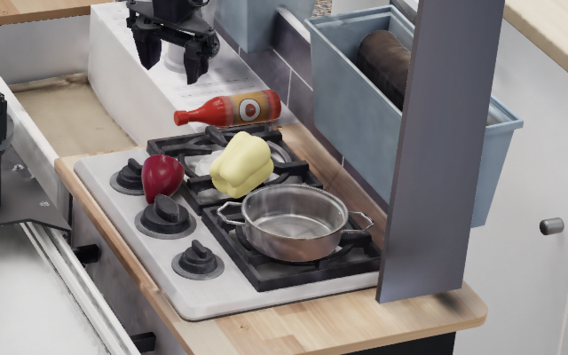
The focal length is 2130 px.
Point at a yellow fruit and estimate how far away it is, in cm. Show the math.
Position in the image: (253, 163)
Opposite edges: (222, 192), (264, 140)
Size in pixels = √((264 - 222)² + (192 - 140)²) = 67 px
True size ≈ 6.5 cm
Distance from the camera = focal length × true size / size in pixels = 2130 × 6.5 / 67 = 206.6 cm
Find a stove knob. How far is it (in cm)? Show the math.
Position in the image: (172, 222)
Opposite edges: (157, 233), (176, 203)
Size in pixels = √((176 - 157)² + (233 - 203)²) = 36 px
True size ≈ 3.5 cm
Distance from the camera = focal length × true size / size in pixels = 2130 × 3.5 / 36 = 207.1 cm
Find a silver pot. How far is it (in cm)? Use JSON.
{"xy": [298, 232], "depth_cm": 198.6}
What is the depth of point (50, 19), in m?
2.434
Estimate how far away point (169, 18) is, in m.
2.034
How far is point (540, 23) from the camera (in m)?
2.359
